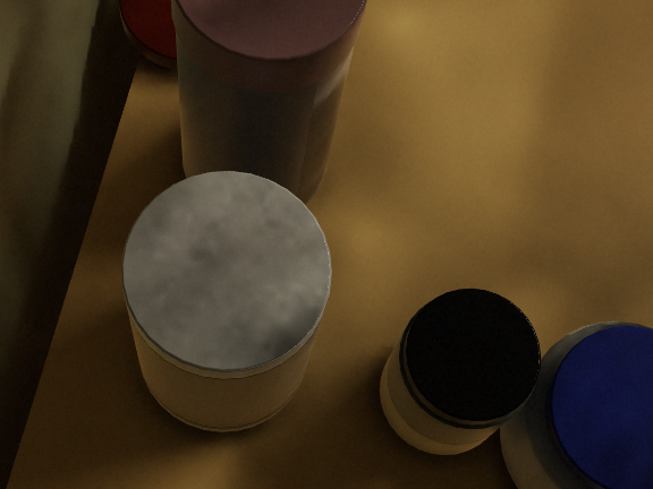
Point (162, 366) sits 54.1 centimeters from the camera.
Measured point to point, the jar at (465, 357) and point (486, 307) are 2.5 centimeters apart.
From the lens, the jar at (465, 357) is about 57.3 centimeters away.
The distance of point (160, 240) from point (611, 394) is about 21.1 centimeters.
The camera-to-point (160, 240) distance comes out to 52.5 centimeters.
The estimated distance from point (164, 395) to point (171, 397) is 0.9 centimeters.
